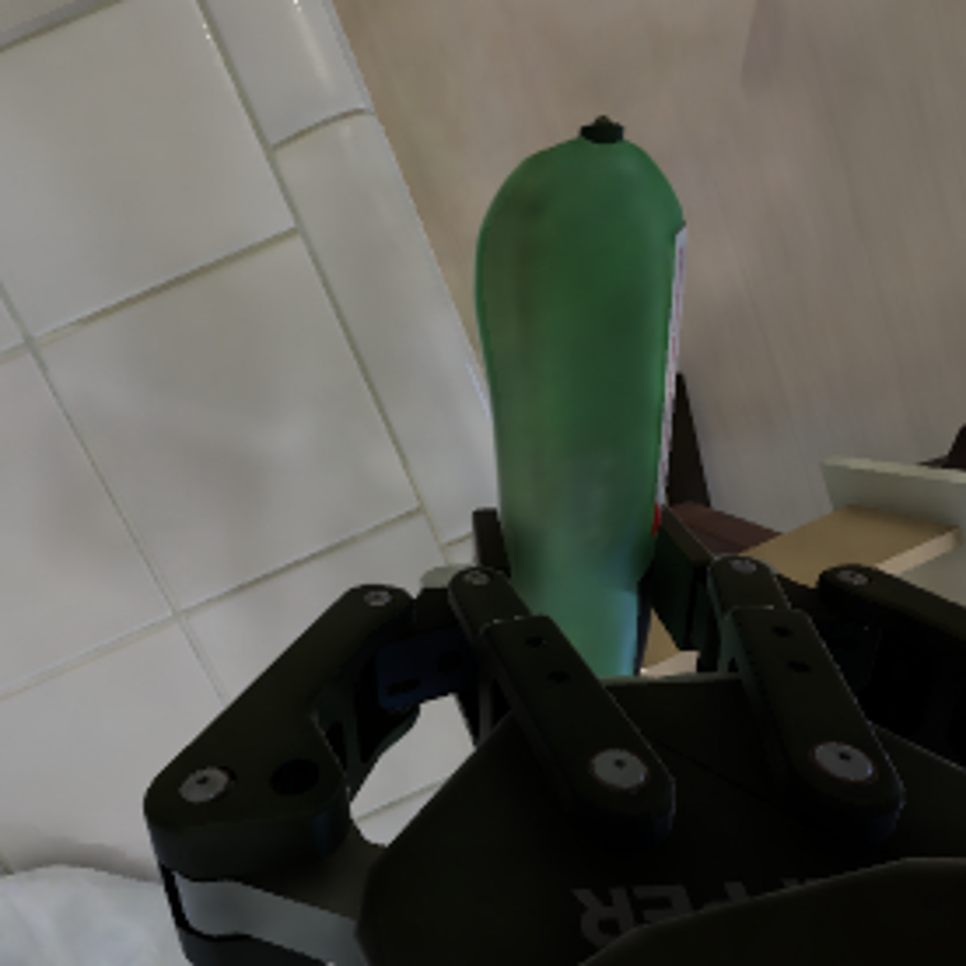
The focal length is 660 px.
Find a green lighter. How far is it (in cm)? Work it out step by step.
Location: (607, 362)
Opposite edges: (490, 395), (671, 395)
Size in pixels = 671 − 490 = 181 px
Actual size ≈ 3.8 cm
Distance = focal length × actual size ÷ size in pixels = 660 × 3.8 ÷ 181 = 13.9 cm
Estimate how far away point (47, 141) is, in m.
0.225
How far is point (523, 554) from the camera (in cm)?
15.1
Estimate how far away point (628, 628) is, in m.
0.160
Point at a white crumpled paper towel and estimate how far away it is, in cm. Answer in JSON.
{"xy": [71, 957], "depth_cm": 25.6}
